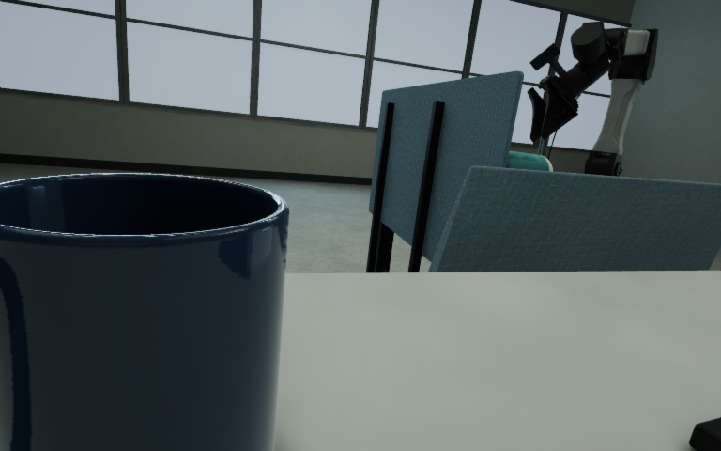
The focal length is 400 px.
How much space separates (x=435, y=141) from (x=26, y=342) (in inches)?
34.24

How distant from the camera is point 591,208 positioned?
2.016ft

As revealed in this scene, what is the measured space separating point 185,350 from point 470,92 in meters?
0.79

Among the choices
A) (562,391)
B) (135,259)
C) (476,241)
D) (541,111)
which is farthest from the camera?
(541,111)

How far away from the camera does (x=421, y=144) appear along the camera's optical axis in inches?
38.63

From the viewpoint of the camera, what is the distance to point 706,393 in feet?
0.72

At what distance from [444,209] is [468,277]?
52.7 cm

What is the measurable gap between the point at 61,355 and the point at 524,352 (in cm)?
22.8

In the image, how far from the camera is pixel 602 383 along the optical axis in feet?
0.71

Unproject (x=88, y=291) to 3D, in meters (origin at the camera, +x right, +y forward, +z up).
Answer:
(-0.054, 0.080, -0.013)

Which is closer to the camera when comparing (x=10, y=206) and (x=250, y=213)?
(x=10, y=206)

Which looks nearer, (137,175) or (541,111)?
(137,175)

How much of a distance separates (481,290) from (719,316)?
196 mm

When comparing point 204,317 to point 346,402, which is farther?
point 346,402

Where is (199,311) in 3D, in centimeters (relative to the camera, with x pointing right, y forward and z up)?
(-3.6, 9.1, -1.9)

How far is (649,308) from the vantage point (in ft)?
1.08

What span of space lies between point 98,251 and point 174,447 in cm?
5.2

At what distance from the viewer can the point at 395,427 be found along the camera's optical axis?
6.69 inches

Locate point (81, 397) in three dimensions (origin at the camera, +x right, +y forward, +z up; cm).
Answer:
(-5.9, 8.6, -3.7)

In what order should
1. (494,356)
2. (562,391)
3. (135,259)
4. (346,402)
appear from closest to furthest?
1. (135,259)
2. (346,402)
3. (562,391)
4. (494,356)

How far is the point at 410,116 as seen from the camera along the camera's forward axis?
1050mm

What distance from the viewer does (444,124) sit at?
2.877ft

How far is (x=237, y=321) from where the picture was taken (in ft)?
0.33
